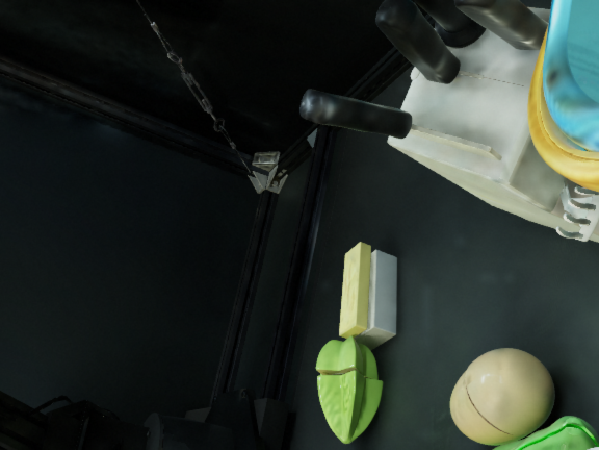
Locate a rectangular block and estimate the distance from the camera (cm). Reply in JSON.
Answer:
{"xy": [384, 274], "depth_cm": 53.4}

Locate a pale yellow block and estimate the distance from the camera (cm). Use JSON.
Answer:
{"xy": [353, 326], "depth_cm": 50.6}

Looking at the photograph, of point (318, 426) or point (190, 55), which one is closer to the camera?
point (318, 426)

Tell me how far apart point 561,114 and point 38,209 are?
2.294 feet

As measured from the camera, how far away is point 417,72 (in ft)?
1.012

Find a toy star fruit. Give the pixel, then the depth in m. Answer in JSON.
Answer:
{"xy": [344, 410], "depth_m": 0.485}

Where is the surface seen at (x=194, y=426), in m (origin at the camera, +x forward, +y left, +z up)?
(0.625, 0.099, -0.190)

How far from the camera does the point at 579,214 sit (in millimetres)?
287

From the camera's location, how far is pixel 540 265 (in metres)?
0.396

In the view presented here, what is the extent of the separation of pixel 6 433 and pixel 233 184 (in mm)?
474

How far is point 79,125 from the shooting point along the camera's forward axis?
854 mm

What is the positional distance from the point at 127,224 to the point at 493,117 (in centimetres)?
62.7

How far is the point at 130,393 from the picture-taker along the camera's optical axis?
80.1 cm

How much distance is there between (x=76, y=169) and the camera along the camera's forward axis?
2.718 feet

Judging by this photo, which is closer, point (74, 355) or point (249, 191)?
point (74, 355)

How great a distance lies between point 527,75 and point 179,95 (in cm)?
60.8

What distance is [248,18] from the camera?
676mm

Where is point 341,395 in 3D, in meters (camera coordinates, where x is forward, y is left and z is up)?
(0.492, -0.031, -0.125)

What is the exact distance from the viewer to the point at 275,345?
2.229 ft

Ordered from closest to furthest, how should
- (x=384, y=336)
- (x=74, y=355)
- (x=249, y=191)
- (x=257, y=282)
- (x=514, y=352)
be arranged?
(x=514, y=352) < (x=384, y=336) < (x=74, y=355) < (x=257, y=282) < (x=249, y=191)

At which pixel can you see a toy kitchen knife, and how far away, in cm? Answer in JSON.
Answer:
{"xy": [404, 15], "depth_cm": 25.4}
